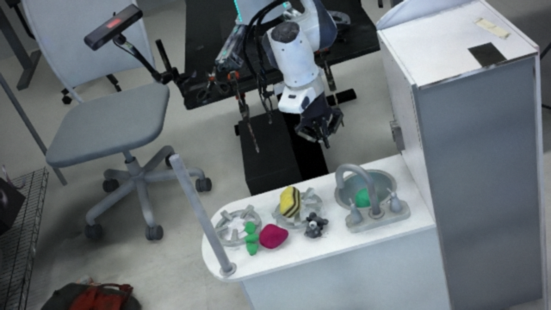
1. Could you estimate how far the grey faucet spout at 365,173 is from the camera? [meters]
Around 1.36 metres.
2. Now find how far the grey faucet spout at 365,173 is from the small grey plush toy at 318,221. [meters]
Around 0.18 metres.
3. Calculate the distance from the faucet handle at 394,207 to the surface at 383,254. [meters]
Around 0.12 metres.
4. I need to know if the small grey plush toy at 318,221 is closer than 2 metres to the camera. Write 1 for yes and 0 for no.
1
